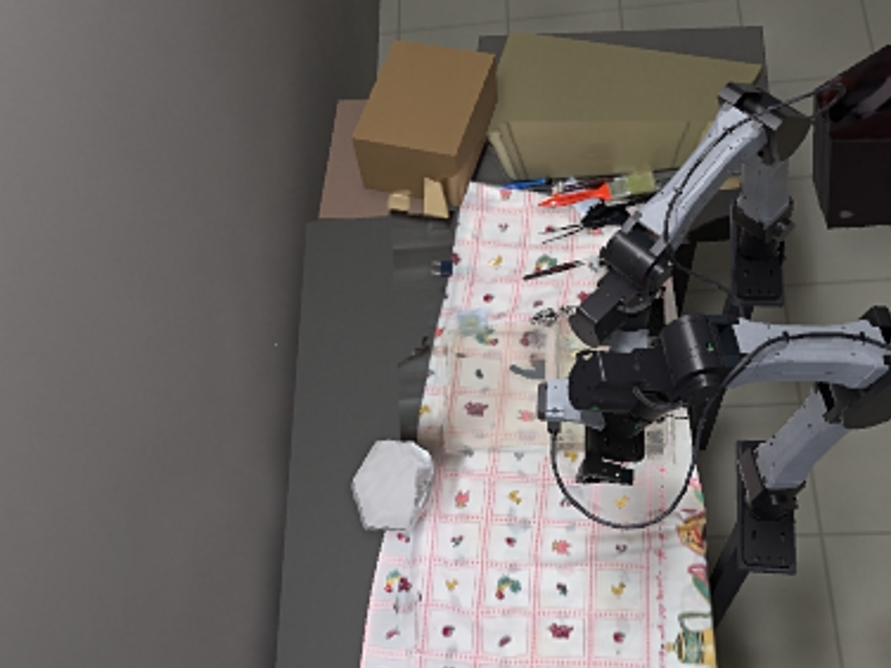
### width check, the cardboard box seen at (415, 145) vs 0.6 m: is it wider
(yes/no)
no

